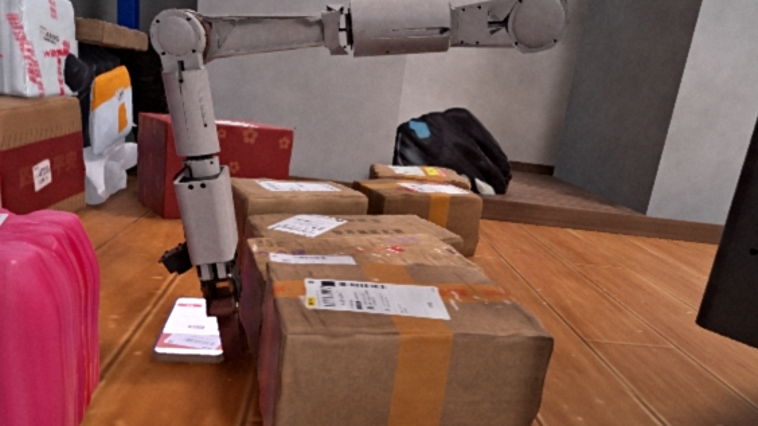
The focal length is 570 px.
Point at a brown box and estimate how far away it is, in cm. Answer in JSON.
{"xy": [348, 340], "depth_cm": 44.0}
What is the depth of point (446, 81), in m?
2.19
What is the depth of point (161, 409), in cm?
53.8
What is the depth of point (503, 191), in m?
1.67
